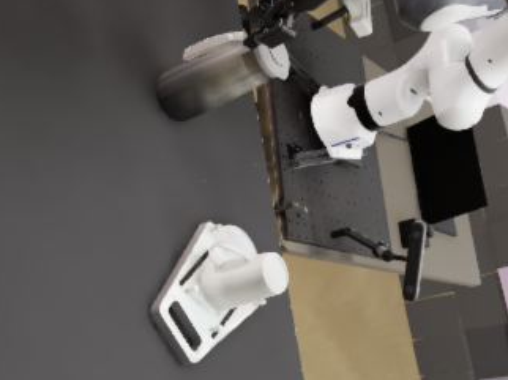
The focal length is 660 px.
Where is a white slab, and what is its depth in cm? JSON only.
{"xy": [177, 290], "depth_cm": 106.5}
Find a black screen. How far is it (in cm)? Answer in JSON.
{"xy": [440, 164], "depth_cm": 206.0}
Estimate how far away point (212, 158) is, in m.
1.270
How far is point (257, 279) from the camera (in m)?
1.059
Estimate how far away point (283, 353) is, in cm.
128.1
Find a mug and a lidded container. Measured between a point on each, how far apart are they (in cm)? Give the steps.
Mug: at (257, 275), depth ≈ 105.9 cm
Lidded container: at (191, 85), depth ≈ 114.3 cm
Difference across the image ≈ 33.5 cm
Depth difference = 114.3 − 105.9 = 8.4 cm
Distance = √(difference across the image² + depth difference²) = √(33.5² + 8.4²) = 34.5 cm
